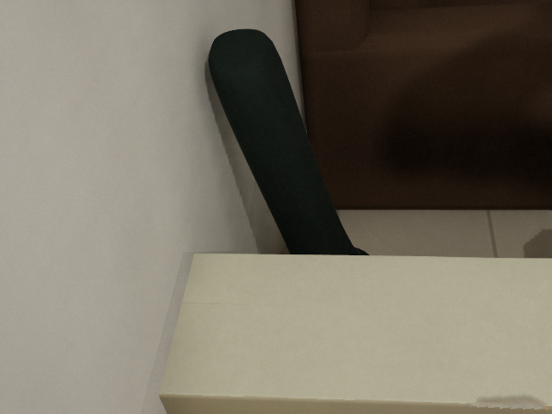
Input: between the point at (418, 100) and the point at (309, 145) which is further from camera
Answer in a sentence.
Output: For the point at (418, 100) versus the point at (309, 145), the deeper object is the point at (418, 100).
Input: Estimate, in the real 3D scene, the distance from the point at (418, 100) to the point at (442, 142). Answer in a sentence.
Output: A straight line from the point at (418, 100) to the point at (442, 142) would be 0.16 m long.
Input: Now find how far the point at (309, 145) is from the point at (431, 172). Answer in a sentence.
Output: Going straight from the point at (431, 172) to the point at (309, 145) covers 1.08 m.
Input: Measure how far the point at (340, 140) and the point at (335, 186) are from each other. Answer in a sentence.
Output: The vector from the point at (340, 140) to the point at (335, 186) has a length of 0.18 m.
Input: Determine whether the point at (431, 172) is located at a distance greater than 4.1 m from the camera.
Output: No
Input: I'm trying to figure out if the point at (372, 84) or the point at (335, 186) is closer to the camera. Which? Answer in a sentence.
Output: Looking at the point at (372, 84) and the point at (335, 186), the camera sits closer to the point at (372, 84).
